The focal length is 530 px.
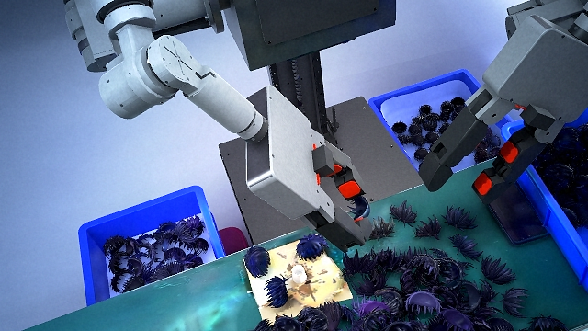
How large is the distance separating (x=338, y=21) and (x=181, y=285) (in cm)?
60.6

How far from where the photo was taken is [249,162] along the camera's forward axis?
0.716 metres

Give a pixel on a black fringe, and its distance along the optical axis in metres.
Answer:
[424,233], 1.047 metres

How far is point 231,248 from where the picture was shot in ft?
4.843

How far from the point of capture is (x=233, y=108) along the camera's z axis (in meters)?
0.677

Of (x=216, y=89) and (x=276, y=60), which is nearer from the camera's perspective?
(x=216, y=89)

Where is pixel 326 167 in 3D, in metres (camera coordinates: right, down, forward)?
(0.048, 0.003, 0.782)

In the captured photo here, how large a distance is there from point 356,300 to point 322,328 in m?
0.119

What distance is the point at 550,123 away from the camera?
0.776m

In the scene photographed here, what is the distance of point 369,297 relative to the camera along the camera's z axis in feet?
3.146

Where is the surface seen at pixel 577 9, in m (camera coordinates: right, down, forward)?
(0.471, -0.259, 0.878)

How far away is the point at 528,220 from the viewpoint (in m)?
1.040

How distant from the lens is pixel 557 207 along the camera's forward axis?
3.136 ft

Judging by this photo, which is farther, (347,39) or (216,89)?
(347,39)

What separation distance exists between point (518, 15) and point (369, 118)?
0.824m

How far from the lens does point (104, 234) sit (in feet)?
4.285

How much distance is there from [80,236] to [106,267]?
0.107 meters
